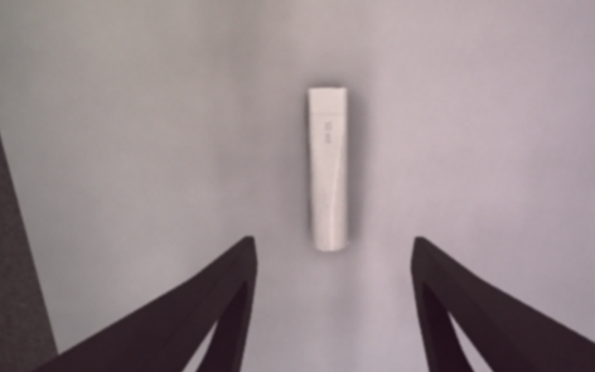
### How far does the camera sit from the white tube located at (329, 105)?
About 16.9 centimeters.

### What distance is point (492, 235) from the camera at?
About 20.2 centimeters.

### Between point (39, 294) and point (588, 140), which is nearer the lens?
Point (588, 140).

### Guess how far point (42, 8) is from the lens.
About 18.8 centimeters.

